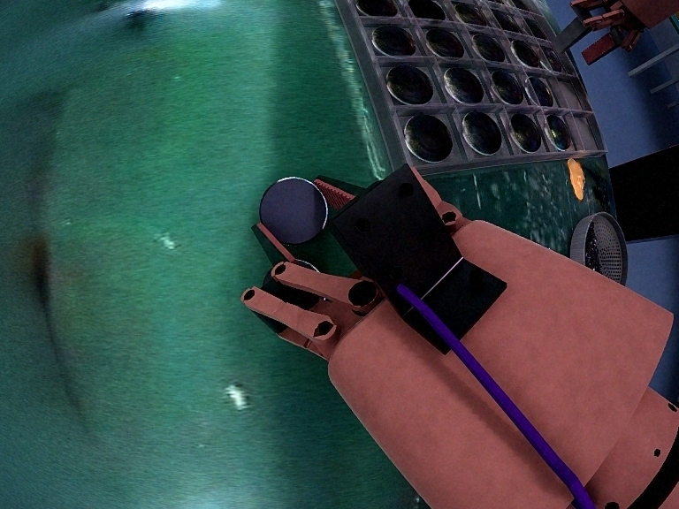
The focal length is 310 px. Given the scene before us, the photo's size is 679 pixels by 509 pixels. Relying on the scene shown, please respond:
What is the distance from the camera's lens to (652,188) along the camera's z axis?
0.313 metres

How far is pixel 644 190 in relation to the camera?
0.330 metres

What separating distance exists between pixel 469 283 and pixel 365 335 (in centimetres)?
3.5

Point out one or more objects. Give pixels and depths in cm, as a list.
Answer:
- round perforated dish (606, 230): 27.1 cm

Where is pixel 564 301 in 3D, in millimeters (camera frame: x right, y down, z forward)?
(61, 13, 68)

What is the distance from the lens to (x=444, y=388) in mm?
69

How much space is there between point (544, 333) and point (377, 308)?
51 millimetres

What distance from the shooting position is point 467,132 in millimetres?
248

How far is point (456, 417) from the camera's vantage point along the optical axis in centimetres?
6.3

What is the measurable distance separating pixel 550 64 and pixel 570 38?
6.7 cm

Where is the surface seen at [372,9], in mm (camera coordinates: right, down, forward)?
(34, -250, 244)

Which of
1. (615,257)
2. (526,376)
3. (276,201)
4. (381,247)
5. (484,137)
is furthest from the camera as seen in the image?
(615,257)

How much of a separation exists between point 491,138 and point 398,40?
0.129 meters

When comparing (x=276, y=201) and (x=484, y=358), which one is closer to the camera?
(x=484, y=358)

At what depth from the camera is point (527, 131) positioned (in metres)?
0.260

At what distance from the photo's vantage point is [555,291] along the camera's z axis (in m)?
0.072

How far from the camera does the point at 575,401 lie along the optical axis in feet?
0.166

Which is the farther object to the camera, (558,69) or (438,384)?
(558,69)
